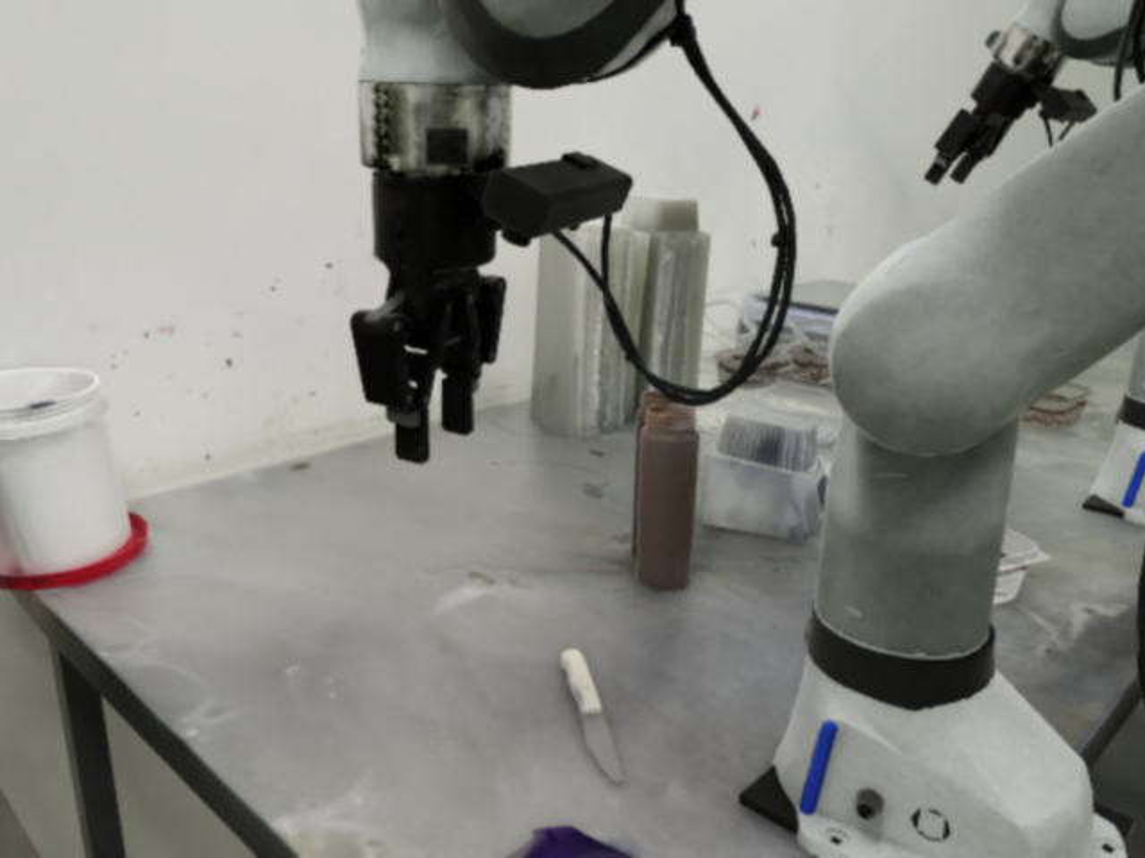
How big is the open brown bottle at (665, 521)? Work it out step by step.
True size ≈ 19.3 cm
Opposite edges: (661, 591), (672, 404)
Size in pixels = √((672 - 661)² + (591 - 404)²) = 187 px
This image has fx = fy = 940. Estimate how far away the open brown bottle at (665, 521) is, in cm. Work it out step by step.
Distance from the camera = focal length · true size / size in pixels = 940 · 19.3 / 187 = 97.0 cm
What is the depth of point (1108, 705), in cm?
77.6
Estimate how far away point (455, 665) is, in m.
0.833
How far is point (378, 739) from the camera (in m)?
0.733
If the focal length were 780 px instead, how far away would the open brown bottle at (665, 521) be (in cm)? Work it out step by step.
Distance from the camera = focal length · true size / size in pixels = 780 · 19.3 / 187 = 80.5 cm
